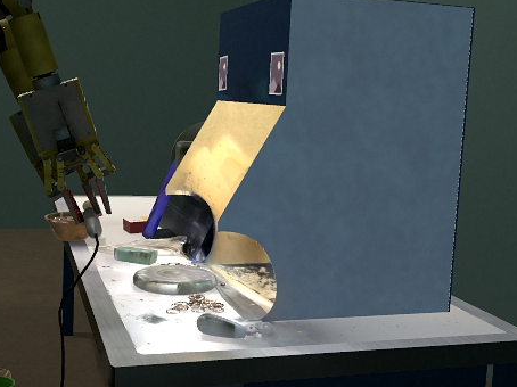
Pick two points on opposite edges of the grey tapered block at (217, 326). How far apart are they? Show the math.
Real size ≈ 6.2 cm
Endpoints: (197, 321), (245, 333)
Size in pixels = √((245 - 197)² + (333 - 321)²) = 49 px
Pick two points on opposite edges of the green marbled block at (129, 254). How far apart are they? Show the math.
Real size ≈ 7.6 cm
Endpoints: (113, 252), (157, 258)
Size in pixels = √((157 - 113)² + (258 - 252)²) = 44 px
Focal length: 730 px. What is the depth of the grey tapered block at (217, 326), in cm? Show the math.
Depth = focal length × real size / size in pixels = 730 × 6.2 / 49 = 92.4 cm
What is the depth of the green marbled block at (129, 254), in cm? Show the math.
Depth = focal length × real size / size in pixels = 730 × 7.6 / 44 = 126.1 cm
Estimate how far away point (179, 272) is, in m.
1.14
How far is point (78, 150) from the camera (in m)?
1.11
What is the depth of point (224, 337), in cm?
89.3
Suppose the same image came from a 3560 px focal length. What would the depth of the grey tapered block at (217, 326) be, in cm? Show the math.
Depth = focal length × real size / size in pixels = 3560 × 6.2 / 49 = 450.4 cm
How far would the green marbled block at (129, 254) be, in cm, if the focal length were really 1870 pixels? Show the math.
Depth = focal length × real size / size in pixels = 1870 × 7.6 / 44 = 323.0 cm
